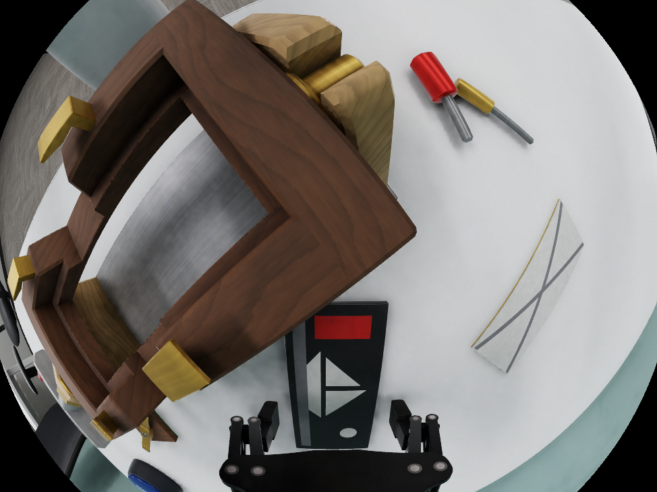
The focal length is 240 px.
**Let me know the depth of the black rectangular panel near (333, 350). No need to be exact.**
It's 5 in away.

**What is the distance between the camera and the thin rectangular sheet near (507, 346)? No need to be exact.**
5 in from the camera.

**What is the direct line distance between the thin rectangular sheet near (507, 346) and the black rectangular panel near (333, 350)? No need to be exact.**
Roughly 5 in.

